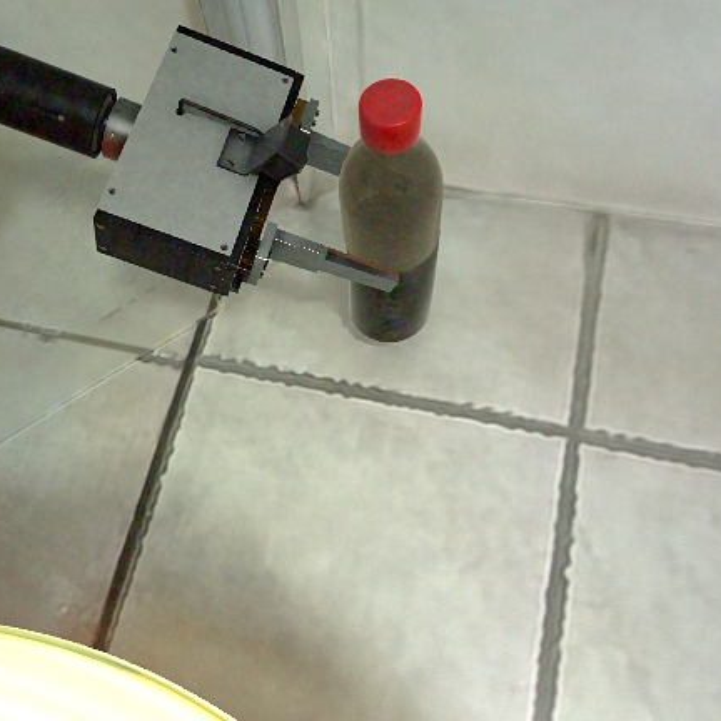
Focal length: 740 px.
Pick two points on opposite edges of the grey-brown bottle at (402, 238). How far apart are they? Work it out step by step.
Actual size ≈ 5.7 cm
Opposite edges: (344, 238), (438, 238)
Size in the image = 438 - 344 = 94 px
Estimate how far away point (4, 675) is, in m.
0.140
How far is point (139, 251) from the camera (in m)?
0.428
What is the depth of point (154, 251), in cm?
42.2
